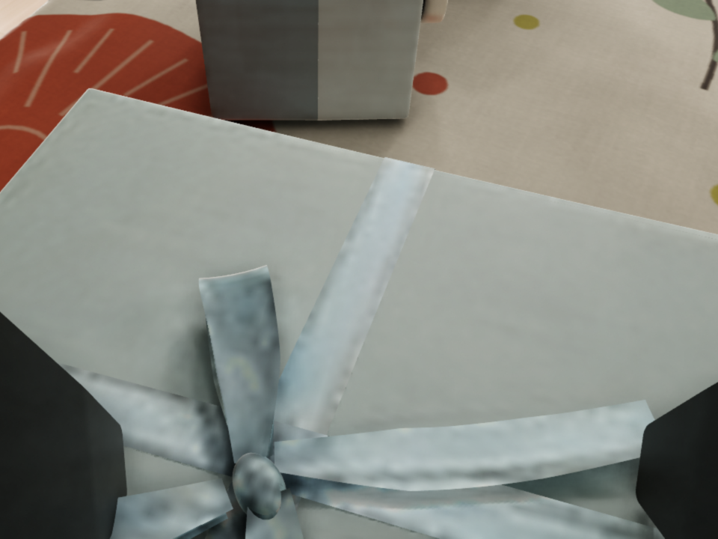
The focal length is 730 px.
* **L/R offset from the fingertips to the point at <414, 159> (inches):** 1 right
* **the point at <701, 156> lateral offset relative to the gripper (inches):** 5 right
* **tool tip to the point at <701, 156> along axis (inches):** 7
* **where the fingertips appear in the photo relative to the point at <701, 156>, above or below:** below
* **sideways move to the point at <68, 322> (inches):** 2 left
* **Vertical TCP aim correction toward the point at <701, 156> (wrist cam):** up
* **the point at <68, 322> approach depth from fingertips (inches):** 1
